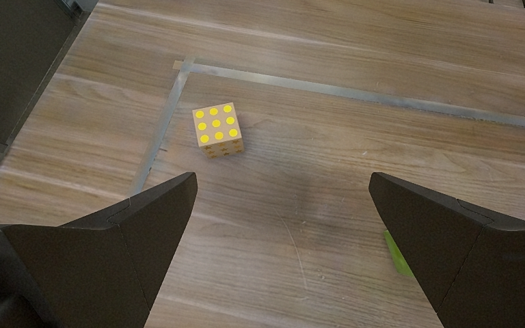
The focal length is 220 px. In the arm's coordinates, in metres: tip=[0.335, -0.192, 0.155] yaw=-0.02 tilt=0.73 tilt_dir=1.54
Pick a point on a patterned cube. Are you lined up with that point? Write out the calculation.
Patterned cube: at (212, 140)
Where the gripper would land if lowered straight down: (269, 213)
Error right in the image ≈ -0.074 m
Error up in the image ≈ 0.089 m
Image right, in the arm's axes = (cos(yaw), sin(yaw)) = (cos(-0.02), sin(-0.02)) = (1.000, -0.020)
Image up, in the arm's axes = (-sin(yaw), cos(yaw)) = (0.020, 1.000)
Move = error right × image right + error up × image up = -0.074 × (1.000, -0.020) + 0.089 × (0.020, 1.000) = (-0.072, 0.090) m
Goal = tip + move = (0.335, -0.192) + (-0.072, 0.090) = (0.263, -0.102) m
Distance to move = √((-0.072)² + 0.090²) = 0.115 m
Lined up (within 0.02 m)? 0.115 ≥ 0.02, so no
